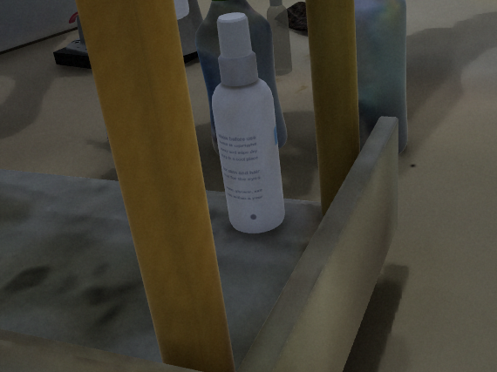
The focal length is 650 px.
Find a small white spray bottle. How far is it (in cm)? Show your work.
Pixel: (265, 209)
Edge pixels: (220, 160), (279, 152)
Size in pixels = √((279 − 220)² + (160 − 152)²) = 60 px
True size ≈ 3.6 cm
Distance = focal length × true size / size in pixels = 650 × 3.6 / 60 = 39.0 cm
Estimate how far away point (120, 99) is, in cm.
18.6
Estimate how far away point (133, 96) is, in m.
0.185
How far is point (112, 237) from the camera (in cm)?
43.0
